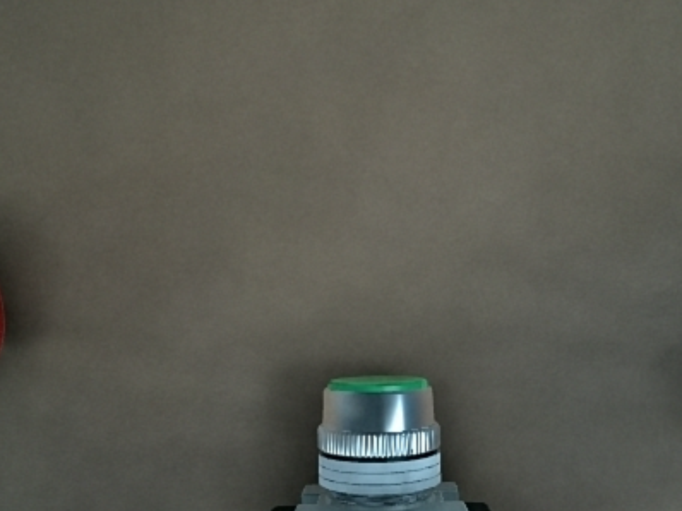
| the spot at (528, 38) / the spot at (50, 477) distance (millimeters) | 168 |
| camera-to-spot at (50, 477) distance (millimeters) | 185 |
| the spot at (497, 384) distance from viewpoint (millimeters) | 181 |
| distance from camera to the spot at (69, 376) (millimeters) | 187 |
